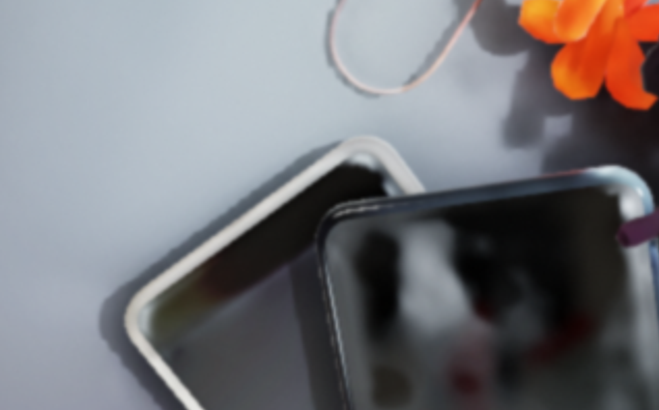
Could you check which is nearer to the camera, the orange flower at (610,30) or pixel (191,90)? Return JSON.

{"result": "orange flower at (610,30)"}

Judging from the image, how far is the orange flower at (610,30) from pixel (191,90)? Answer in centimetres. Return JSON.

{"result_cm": 10.7}

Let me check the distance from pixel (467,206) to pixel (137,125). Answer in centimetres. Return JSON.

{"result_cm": 8.9}

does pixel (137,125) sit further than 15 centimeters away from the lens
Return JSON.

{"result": true}

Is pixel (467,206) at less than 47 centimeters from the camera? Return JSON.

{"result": true}

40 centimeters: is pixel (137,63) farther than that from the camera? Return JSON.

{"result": false}

